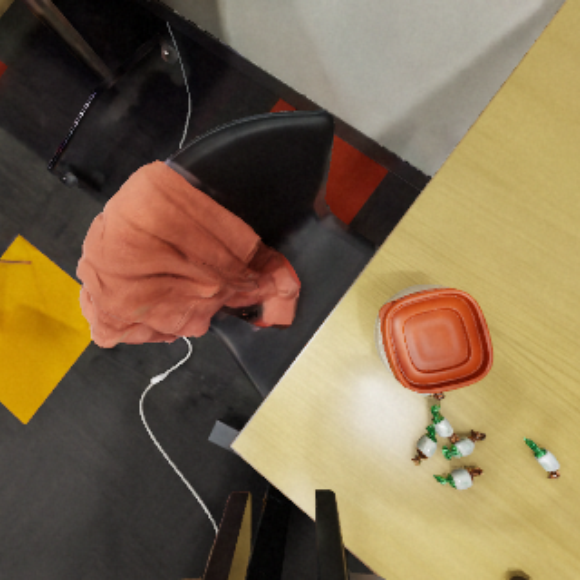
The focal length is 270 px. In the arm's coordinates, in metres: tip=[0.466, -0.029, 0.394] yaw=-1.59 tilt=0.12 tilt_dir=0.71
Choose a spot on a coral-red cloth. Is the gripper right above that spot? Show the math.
Coral-red cloth: at (145, 254)
Going straight down, the gripper lands at: (313, 363)
Offset right in the image: about -0.210 m
Offset up in the image: about 0.146 m
Image right, in the arm's axes = (cos(yaw), sin(yaw)) = (cos(-1.59), sin(-1.59)) = (-0.019, -1.000)
Image up, in the arm's axes = (-sin(yaw), cos(yaw)) = (1.000, -0.019)
Move = offset right * image right + offset up * image up = -0.210 * (-0.019, -1.000) + 0.146 * (1.000, -0.019) = (0.150, 0.207) m
Target = tip + move = (0.466, -0.029) + (0.150, 0.207) = (0.616, 0.178) m
Distance to move = sqrt(0.150^2 + 0.207^2) = 0.256 m
Lined up (within 0.02 m)? 0.256 >= 0.02, so no
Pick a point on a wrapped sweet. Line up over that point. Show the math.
Wrapped sweet: at (544, 457)
Going straight down, the gripper lands at: (313, 363)
Offset right in the image: about 0.296 m
Offset up in the image: about -0.111 m
Image right, in the arm's axes = (cos(yaw), sin(yaw)) = (cos(-1.59), sin(-1.59)) = (-0.019, -1.000)
Image up, in the arm's axes = (-sin(yaw), cos(yaw)) = (1.000, -0.019)
Move = offset right * image right + offset up * image up = 0.296 * (-0.019, -1.000) + (-0.111) * (1.000, -0.019) = (-0.117, -0.294) m
Target = tip + move = (0.466, -0.029) + (-0.117, -0.294) = (0.349, -0.323) m
Distance to move = sqrt((-0.117)^2 + (-0.294)^2) = 0.316 m
Lined up before moving (within 0.02 m)? 0.316 >= 0.02, so no
